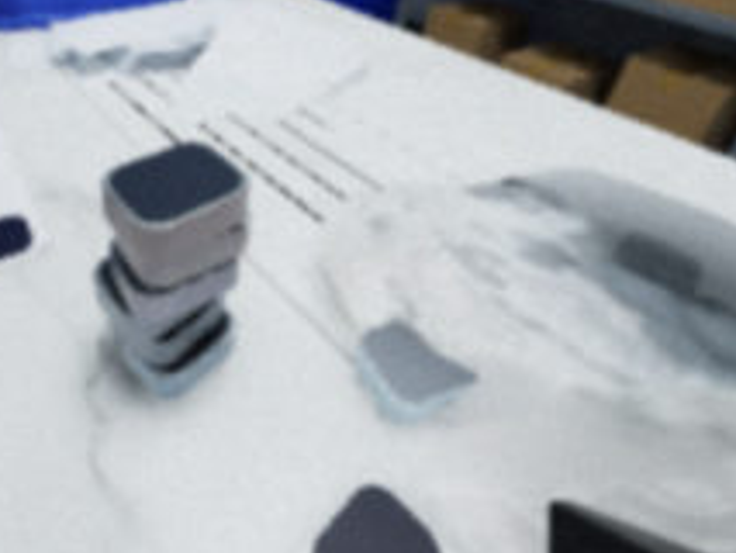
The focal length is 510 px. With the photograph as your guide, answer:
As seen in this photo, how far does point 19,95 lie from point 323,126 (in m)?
0.325

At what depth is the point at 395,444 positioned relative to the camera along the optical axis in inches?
12.24

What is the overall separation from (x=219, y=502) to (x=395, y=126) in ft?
1.286

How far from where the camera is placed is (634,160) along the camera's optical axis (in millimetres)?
583

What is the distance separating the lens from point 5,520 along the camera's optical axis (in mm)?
229

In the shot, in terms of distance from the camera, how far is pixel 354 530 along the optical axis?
0.271 metres

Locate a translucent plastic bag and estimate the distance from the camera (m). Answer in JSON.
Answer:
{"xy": [682, 316], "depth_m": 0.381}

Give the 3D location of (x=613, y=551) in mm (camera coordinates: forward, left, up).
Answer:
(83, -25, -28)

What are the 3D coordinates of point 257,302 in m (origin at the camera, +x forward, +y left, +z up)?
(0.343, 0.078, -0.009)

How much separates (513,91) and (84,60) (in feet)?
1.712

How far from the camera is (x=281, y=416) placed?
30.0 centimetres

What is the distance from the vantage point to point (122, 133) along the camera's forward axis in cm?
42.9

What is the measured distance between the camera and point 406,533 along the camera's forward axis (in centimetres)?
27.8

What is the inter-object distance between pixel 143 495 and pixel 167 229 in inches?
5.34

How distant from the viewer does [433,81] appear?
637 mm
